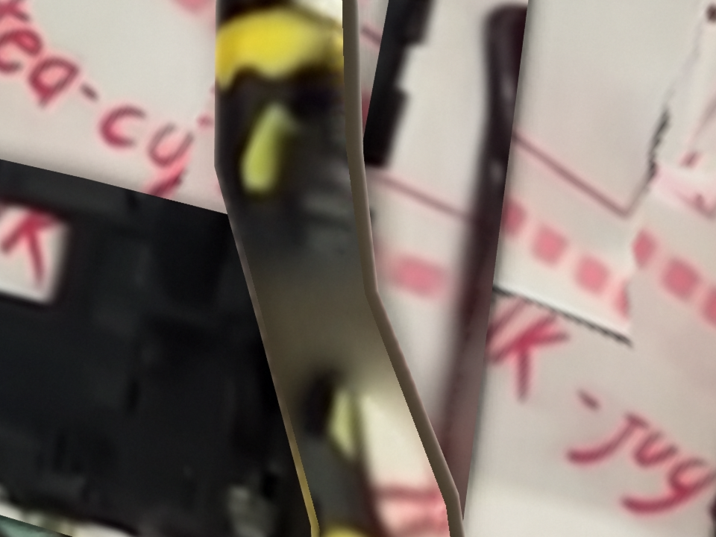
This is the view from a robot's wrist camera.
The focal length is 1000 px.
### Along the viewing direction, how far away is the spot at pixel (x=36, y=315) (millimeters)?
Estimated at 127 mm.

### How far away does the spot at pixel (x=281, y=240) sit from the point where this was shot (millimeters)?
Roughly 85 mm from the viewpoint.

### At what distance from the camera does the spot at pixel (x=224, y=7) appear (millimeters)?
Somewhere near 88 mm.

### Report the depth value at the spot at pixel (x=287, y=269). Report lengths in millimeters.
85 mm or so.

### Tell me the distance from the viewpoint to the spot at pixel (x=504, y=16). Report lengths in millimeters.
Around 120 mm.

